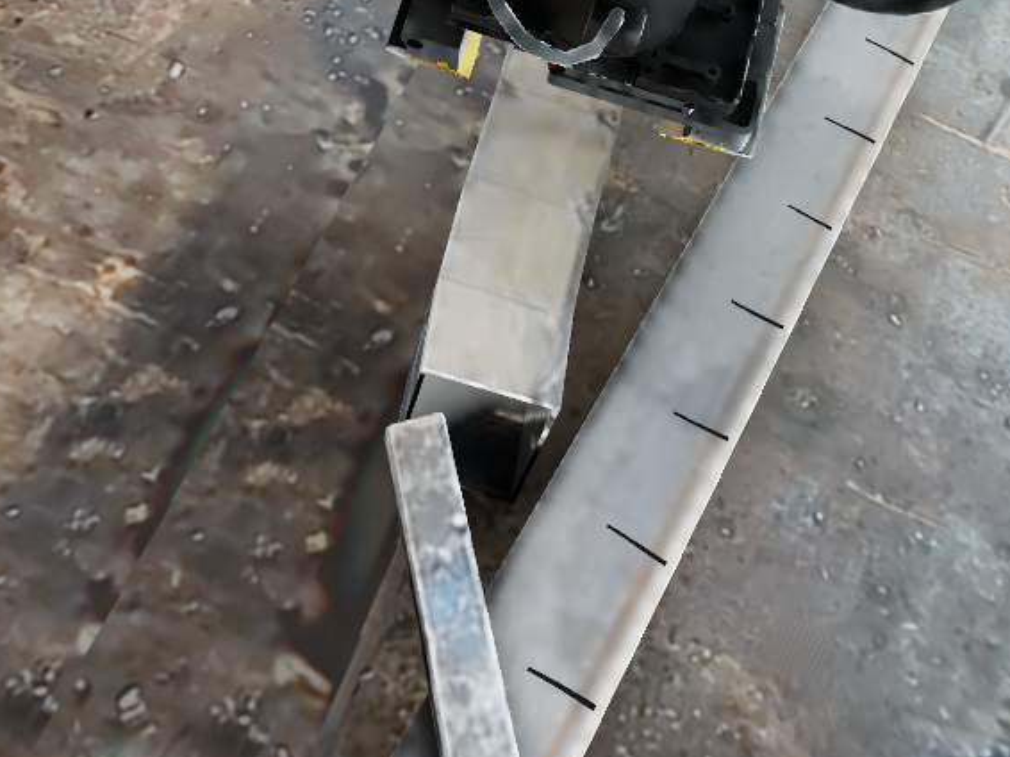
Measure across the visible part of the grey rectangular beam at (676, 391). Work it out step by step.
True size ≈ 4.6 cm
Edge pixels: (619, 363), (743, 424)
Apparent size = √((743 - 619)² + (424 - 363)²) = 138 px
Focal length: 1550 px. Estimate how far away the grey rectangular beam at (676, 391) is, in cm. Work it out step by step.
Depth = focal length × true size / apparent size = 1550 × 4.6 / 138 = 51.7 cm
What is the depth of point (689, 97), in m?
0.497
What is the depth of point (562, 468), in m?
0.491
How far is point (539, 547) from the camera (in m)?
0.472
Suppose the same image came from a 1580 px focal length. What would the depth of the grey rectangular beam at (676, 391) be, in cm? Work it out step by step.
Depth = focal length × true size / apparent size = 1580 × 4.6 / 138 = 52.7 cm
